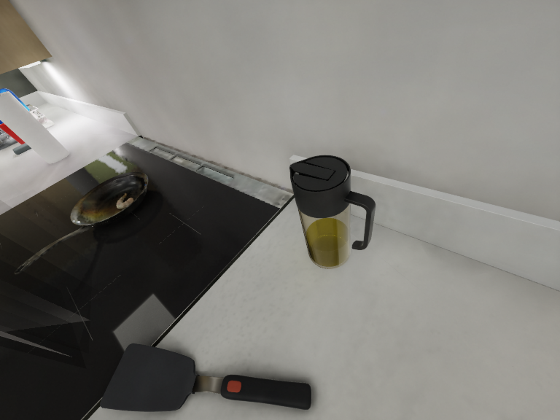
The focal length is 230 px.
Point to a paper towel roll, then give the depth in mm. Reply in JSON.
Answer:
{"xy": [32, 129], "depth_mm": 962}

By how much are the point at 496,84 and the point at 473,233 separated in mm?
199

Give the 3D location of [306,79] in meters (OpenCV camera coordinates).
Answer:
(0.040, -0.198, 0.355)

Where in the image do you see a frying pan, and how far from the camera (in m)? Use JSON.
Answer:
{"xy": [91, 208], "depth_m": 0.686}

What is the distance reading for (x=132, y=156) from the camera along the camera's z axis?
0.912m

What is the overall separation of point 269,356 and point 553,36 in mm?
446

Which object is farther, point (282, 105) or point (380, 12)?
point (282, 105)

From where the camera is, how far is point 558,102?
8.33 inches

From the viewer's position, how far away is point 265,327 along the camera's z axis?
0.363m

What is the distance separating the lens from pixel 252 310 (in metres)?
0.385

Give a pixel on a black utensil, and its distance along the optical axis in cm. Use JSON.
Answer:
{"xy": [155, 380], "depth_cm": 32.8}

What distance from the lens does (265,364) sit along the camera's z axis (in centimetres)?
32.7

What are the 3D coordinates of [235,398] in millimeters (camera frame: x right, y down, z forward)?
(-54, 231, 287)

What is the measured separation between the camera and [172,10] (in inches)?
17.08

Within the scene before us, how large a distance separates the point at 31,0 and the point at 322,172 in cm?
126.6

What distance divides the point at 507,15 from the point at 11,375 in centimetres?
80.9

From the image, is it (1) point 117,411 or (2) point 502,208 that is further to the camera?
(1) point 117,411

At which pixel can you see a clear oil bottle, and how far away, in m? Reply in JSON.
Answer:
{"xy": [325, 243], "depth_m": 0.349}

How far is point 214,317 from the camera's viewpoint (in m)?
0.391

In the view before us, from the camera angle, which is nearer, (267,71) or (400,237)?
(267,71)

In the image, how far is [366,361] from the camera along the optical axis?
305 millimetres
